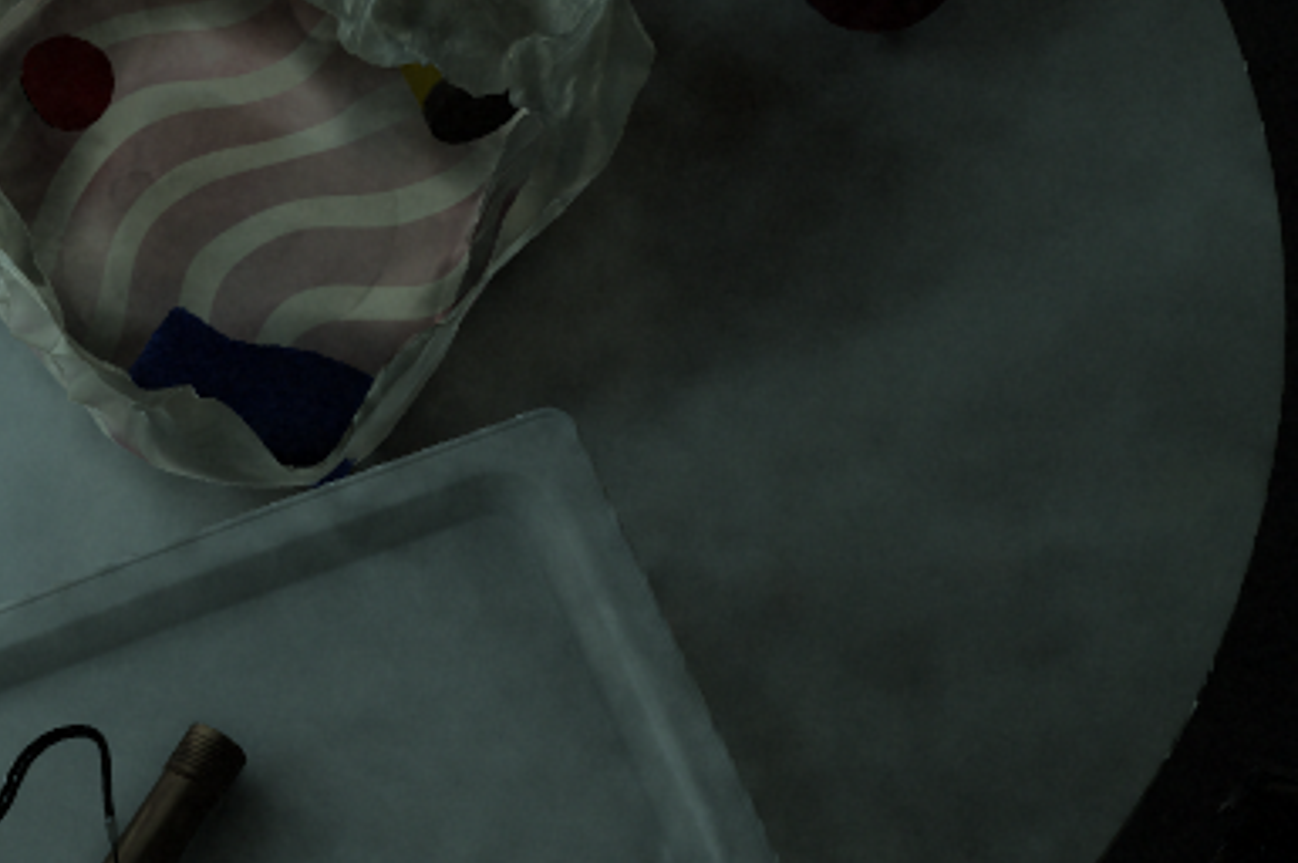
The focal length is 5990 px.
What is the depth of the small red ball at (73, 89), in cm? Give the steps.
Real size ≈ 4.5 cm
Edges: (47, 37), (90, 124)
Apparent size = sqrt((90 - 47)^2 + (124 - 37)^2) = 97 px
Distance from the camera = focal length * real size / apparent size = 5990 * 4.5 / 97 = 277.9 cm
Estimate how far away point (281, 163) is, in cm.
280.0
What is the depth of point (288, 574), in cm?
251.4
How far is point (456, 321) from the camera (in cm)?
267.1
